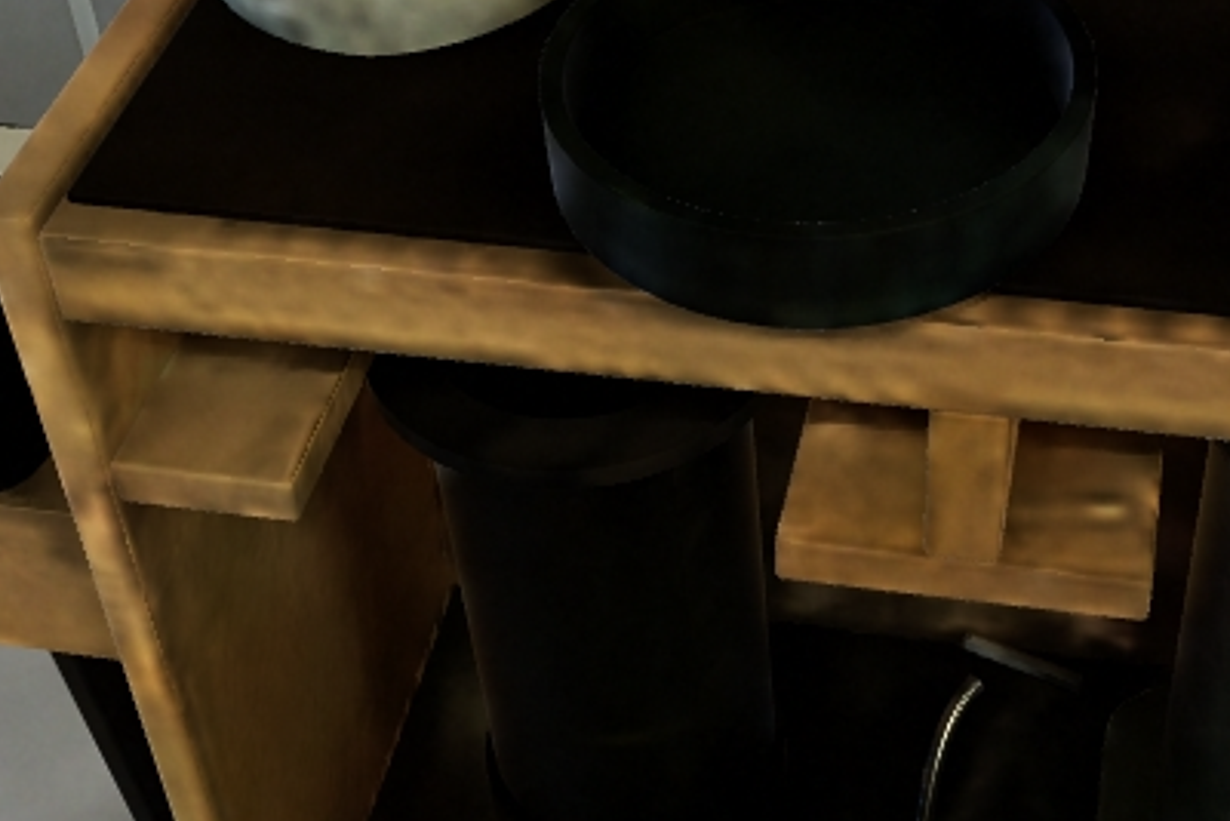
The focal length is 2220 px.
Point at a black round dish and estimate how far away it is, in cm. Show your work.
Pixel: (730, 87)
Edge pixels: (545, 121), (1091, 121)
Size in the image = 1091 - 545 = 546 px
True size: about 6.6 cm
Distance from the camera = focal length * true size / size in the image = 2220 * 6.6 / 546 = 26.8 cm
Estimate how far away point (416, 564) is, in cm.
45.8
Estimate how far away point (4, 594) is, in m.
0.340
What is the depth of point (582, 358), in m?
0.279
